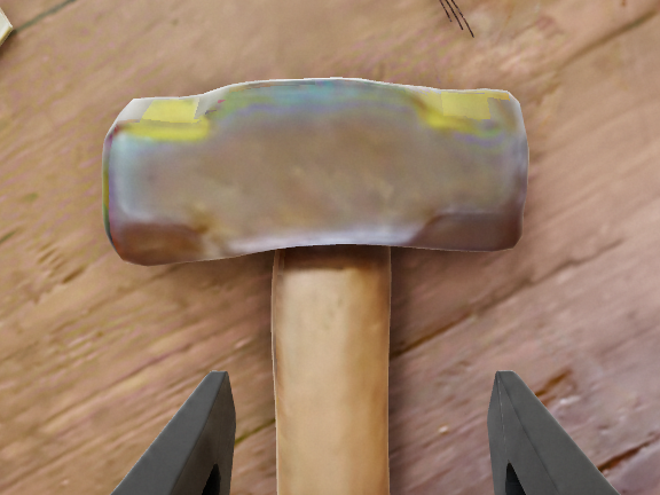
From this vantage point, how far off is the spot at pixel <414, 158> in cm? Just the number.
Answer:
14.4
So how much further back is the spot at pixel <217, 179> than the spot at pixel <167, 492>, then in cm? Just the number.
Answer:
6.6
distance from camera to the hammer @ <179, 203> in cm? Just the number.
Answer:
14.7
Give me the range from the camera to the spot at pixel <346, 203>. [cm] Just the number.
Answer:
14.5
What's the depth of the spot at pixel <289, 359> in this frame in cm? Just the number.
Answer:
15.5
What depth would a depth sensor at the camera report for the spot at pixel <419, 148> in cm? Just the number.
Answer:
14.3
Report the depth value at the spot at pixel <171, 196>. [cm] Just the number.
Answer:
14.7
